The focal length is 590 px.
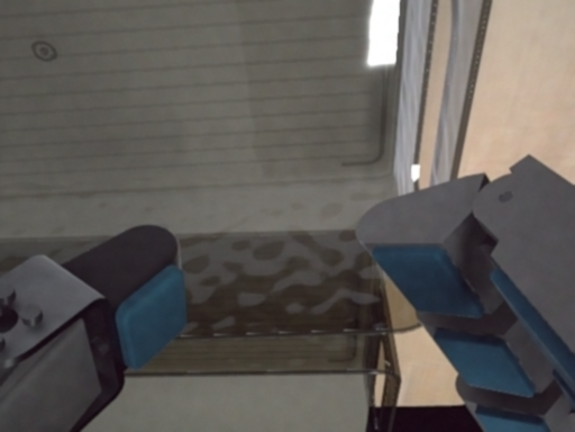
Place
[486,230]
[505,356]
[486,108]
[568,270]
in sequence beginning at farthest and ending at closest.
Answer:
[486,108]
[505,356]
[486,230]
[568,270]

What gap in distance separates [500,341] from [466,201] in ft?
0.116

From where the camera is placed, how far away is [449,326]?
0.146 meters

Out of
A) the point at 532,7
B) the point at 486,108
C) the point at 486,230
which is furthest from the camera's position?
the point at 486,108

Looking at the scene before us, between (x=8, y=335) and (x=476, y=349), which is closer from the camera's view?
(x=8, y=335)

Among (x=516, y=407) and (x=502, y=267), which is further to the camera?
(x=516, y=407)

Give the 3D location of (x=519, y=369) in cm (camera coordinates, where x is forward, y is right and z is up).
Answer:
(14.0, 5.5, -3.6)

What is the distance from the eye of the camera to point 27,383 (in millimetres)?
108

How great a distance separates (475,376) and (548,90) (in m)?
0.161

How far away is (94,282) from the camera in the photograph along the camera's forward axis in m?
0.127

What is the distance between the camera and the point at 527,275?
10.0 centimetres

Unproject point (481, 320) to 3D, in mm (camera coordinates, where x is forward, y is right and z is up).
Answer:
(141, 46, -25)

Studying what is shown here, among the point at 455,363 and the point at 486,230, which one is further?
the point at 455,363

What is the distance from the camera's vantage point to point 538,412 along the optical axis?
151 millimetres

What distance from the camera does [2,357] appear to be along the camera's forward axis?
0.105 metres

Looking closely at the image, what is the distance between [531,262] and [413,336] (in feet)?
1.124

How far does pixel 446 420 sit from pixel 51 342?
126.7 centimetres

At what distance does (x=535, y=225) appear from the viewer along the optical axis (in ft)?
0.351

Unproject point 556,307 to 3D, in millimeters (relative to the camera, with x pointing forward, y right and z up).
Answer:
(92, 42, -14)

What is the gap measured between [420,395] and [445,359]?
2.64 inches

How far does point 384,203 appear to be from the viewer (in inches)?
5.62

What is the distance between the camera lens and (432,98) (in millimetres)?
266

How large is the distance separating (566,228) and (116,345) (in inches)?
3.68
